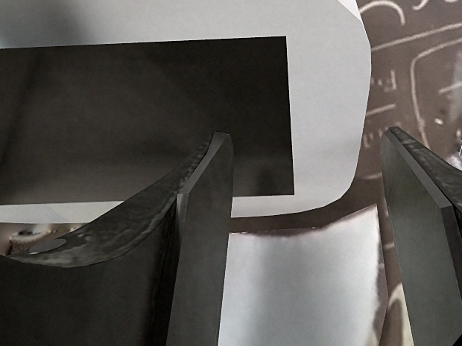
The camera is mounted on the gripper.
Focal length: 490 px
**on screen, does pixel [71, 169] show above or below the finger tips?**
below

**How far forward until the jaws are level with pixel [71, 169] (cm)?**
0.9 cm

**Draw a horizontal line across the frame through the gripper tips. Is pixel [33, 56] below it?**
no

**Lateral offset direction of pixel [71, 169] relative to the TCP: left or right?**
left

